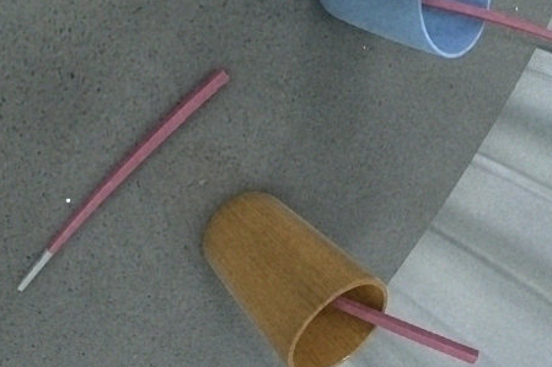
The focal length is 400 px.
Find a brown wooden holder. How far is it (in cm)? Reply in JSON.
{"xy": [264, 243], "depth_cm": 26.5}
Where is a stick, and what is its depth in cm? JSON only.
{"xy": [216, 76], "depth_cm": 24.7}
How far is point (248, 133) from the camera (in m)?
0.292
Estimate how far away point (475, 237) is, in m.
0.510
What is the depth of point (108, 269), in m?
0.280
